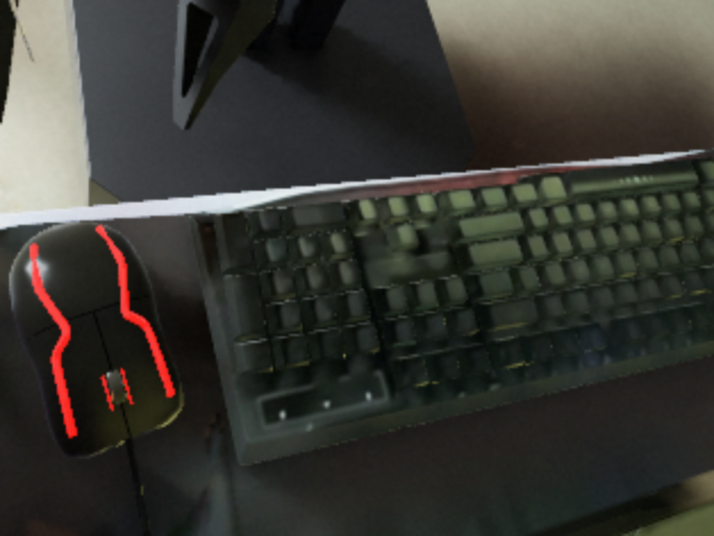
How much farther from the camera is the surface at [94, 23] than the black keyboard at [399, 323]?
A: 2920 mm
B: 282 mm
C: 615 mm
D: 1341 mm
C
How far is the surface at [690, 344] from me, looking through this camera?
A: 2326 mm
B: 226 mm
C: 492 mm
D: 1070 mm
C
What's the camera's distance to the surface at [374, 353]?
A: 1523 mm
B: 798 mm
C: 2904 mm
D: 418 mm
D
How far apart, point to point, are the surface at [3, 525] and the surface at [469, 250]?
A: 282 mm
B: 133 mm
A
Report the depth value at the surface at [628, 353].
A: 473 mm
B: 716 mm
A
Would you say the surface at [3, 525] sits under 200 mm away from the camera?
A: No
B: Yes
A
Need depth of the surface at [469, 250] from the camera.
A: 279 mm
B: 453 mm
B
